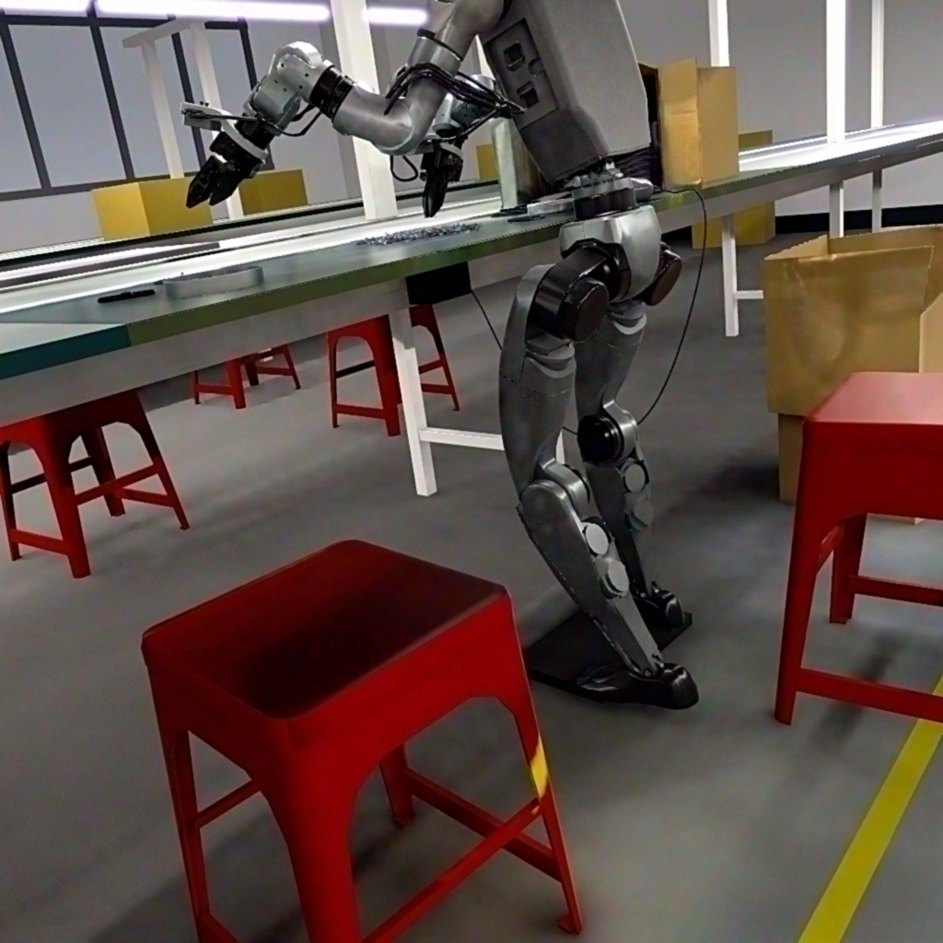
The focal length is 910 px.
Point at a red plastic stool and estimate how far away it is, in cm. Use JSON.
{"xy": [248, 675], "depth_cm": 81.3}
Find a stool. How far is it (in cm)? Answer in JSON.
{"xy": [894, 453], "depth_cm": 115.9}
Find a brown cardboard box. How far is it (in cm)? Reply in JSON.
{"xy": [686, 104], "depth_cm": 170.1}
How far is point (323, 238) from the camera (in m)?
1.900
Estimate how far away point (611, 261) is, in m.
1.245
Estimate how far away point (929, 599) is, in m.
1.494
